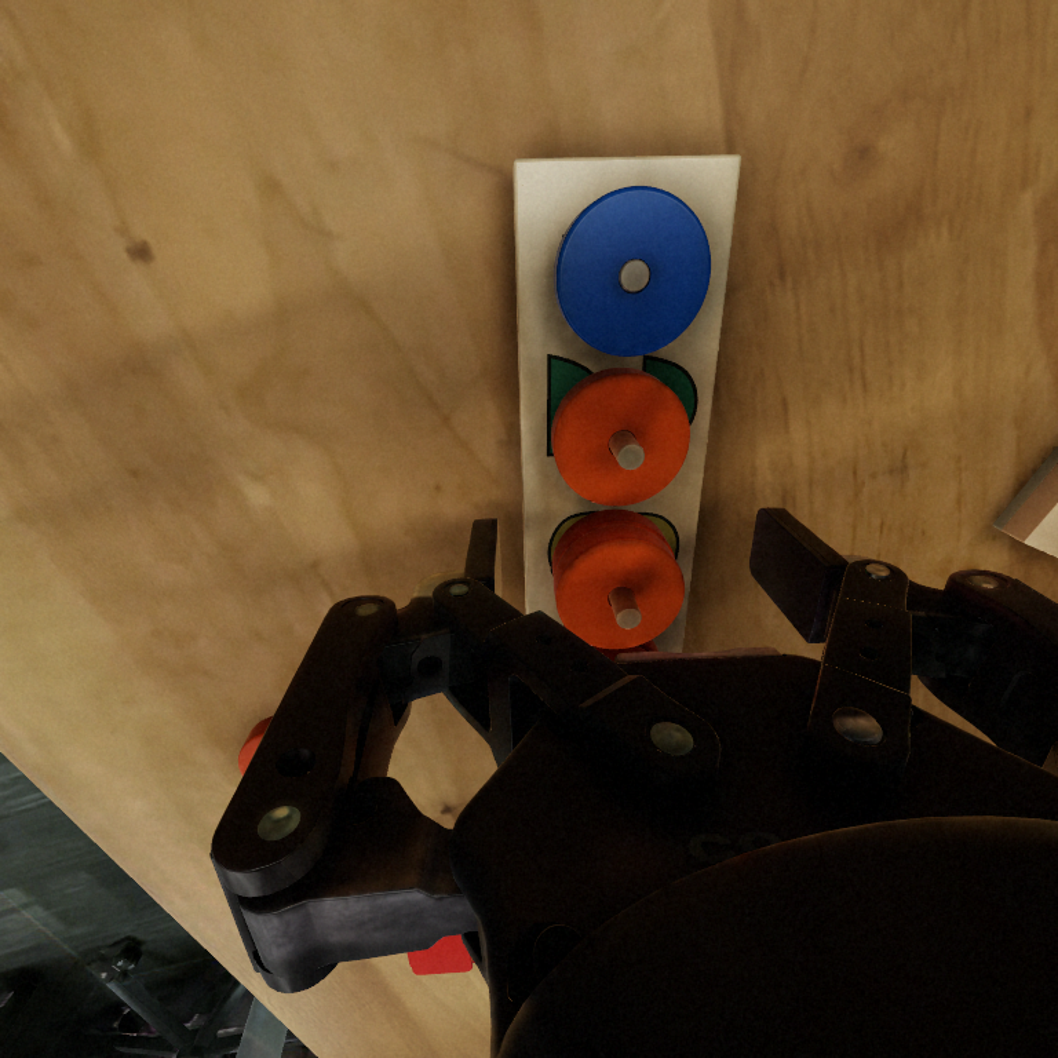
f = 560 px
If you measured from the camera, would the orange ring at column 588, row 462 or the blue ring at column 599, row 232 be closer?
The blue ring.
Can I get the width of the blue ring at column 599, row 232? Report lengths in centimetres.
3.7 centimetres.
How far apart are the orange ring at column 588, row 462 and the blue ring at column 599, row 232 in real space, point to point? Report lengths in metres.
0.054 metres.
